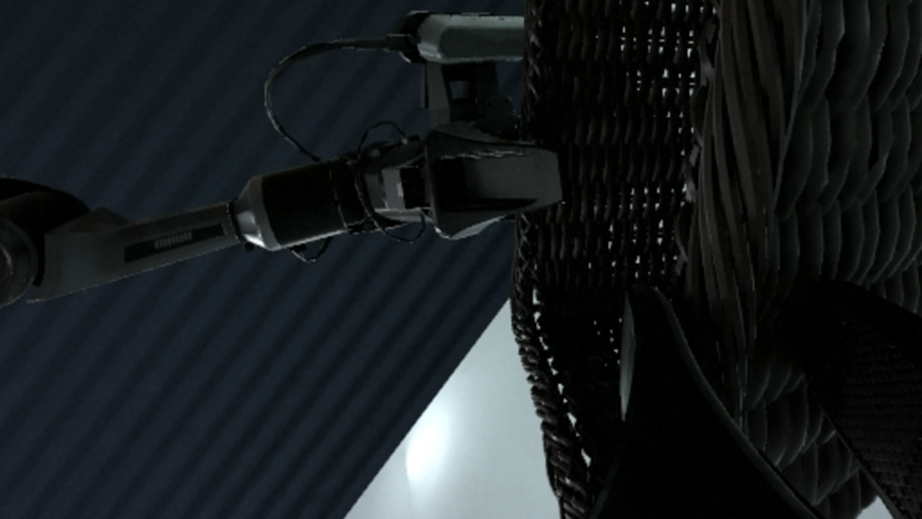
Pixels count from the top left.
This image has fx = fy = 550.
does the gripper need to shift left to line up with the surface at (573,105)
Yes

The surface at (589,498) on the left side of the tool?
Yes

Please report the left/right offset of the surface at (885,136) from the gripper. Tell me briefly.
From here, 27 millimeters right.

In the direction the gripper is pointing, how far off is the surface at (589,498)? Tell me briefly.
Around 29 millimeters forward.

up/down in my cam frame to face the surface at (885,136)
Answer in a sentence.
Go up to aim at the surface at (885,136).

How far forward is the surface at (573,105), measured from the fingertips along where the gripper points? Answer in a sentence.
That'd be 163 millimeters.

